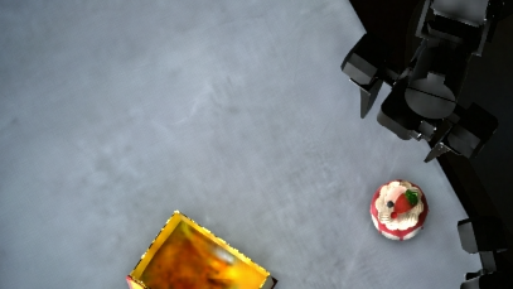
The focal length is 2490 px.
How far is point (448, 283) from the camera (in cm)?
295.3
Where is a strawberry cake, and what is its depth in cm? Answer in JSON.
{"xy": [401, 220], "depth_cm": 292.3}
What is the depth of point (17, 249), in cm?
298.1
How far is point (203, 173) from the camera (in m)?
2.990
